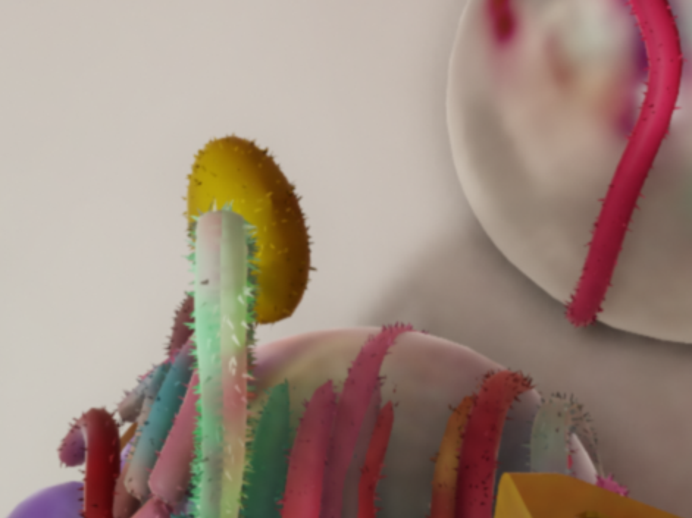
From this vantage point, how far off is the point at (x=538, y=259) (centimetres)? A rough figure will do. Spell it out.
Twenty-one centimetres.
depth check: the point at (x=265, y=311) vs the point at (x=467, y=44), which is farther
The point at (x=467, y=44).
How far off is the point at (x=218, y=214) from whoever took this picture (centimetres)? A rough figure will do. Spell it out.
Ten centimetres.
